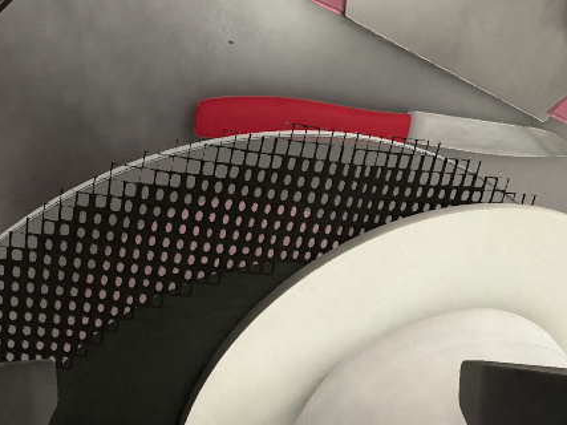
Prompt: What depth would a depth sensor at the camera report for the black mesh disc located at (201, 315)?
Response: 21.4 cm

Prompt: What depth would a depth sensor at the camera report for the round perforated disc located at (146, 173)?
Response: 19.1 cm

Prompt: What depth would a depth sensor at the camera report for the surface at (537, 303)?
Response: 24.4 cm

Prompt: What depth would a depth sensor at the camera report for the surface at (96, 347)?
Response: 20.9 cm

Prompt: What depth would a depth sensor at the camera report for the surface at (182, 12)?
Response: 26.7 cm

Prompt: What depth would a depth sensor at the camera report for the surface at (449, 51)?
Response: 30.0 cm

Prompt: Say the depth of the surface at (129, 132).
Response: 28.2 cm

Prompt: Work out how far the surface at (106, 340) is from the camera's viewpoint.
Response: 20.9 cm

